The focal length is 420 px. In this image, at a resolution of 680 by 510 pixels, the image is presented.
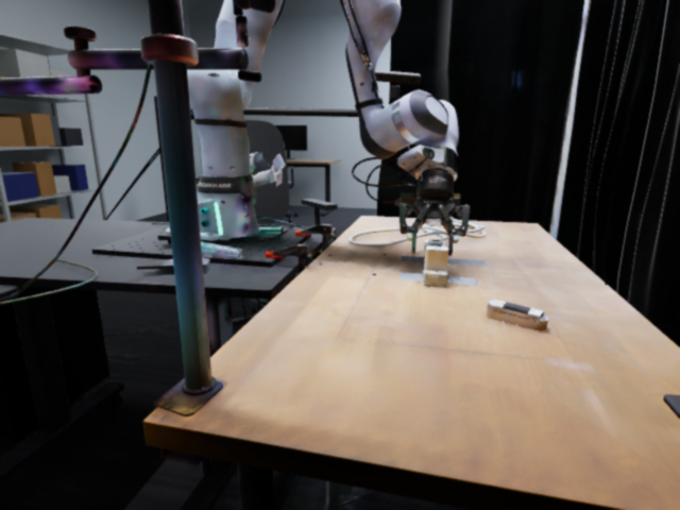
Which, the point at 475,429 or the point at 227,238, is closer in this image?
the point at 475,429

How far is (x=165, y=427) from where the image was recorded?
40.4cm

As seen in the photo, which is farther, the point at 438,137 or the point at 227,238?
the point at 227,238

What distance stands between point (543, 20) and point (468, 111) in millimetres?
328

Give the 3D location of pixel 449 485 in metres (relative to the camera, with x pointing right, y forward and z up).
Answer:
(0.091, 0.345, -0.189)

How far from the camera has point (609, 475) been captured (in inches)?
13.68

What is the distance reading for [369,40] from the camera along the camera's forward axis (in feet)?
2.793

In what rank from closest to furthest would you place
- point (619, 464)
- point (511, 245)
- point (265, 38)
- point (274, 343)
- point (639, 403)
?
point (619, 464)
point (639, 403)
point (274, 343)
point (265, 38)
point (511, 245)

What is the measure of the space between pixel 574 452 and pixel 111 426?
1630mm

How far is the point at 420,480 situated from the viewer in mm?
351

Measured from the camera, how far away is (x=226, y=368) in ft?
1.659

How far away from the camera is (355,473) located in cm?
36.5

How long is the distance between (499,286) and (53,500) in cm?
138.0

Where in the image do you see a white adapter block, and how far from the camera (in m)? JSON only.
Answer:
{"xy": [436, 255], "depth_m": 0.784}

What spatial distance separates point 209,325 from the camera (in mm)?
1091

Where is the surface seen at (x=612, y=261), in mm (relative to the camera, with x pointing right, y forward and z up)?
(520, 800, -13)

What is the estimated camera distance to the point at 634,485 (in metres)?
0.338

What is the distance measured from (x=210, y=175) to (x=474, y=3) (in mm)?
994
